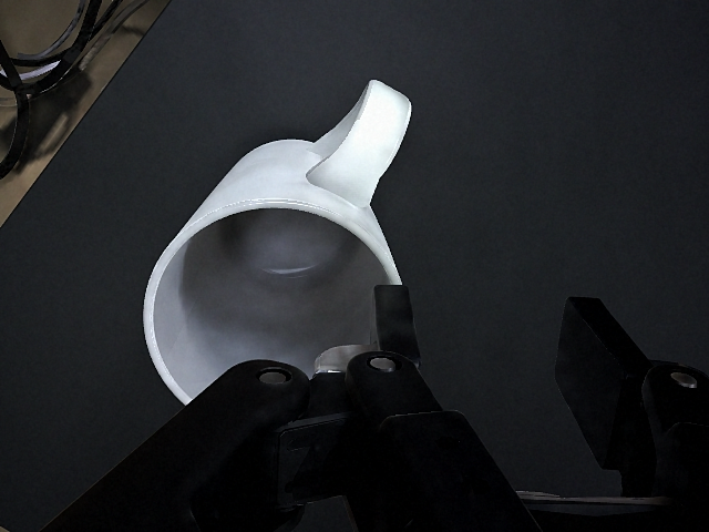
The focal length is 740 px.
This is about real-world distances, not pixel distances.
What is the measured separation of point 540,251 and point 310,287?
11.4 cm

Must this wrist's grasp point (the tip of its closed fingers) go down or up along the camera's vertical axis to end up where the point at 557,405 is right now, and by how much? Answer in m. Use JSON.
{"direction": "down", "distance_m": 0.060}

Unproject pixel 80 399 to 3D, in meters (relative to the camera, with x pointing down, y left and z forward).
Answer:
(0.069, 0.142, 0.386)

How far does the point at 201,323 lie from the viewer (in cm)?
28.5

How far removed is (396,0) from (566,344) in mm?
207

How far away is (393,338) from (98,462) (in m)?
0.312

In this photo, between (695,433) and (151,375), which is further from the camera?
(151,375)

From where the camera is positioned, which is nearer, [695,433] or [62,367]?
[695,433]

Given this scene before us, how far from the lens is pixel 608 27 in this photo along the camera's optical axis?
0.329 m

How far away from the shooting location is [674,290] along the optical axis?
1.230ft

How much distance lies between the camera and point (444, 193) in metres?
0.353

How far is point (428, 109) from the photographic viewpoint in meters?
0.339

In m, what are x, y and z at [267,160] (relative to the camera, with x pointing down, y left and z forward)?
(-0.041, 0.034, 0.289)

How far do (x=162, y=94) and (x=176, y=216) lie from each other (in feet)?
0.187

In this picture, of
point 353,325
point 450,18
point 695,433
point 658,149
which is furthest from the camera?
point 658,149

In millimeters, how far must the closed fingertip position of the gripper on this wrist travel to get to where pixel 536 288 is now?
209

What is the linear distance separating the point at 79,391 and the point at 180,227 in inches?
4.18

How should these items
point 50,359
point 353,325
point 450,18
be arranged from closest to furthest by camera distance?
point 353,325 < point 450,18 < point 50,359

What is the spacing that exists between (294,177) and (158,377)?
174 mm

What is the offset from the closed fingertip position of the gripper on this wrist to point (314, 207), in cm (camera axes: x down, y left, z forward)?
(-3.2, 4.2, 5.2)

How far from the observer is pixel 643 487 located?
0.128m

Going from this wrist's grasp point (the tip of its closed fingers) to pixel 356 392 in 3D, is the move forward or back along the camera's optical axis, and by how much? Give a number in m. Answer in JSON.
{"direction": "back", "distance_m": 0.054}

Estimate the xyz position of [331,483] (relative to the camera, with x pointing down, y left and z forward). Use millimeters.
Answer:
(36, 4, 123)

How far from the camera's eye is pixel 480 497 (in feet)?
0.276

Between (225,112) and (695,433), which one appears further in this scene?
(225,112)

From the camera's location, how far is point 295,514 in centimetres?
12.1

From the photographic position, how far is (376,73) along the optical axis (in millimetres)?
333
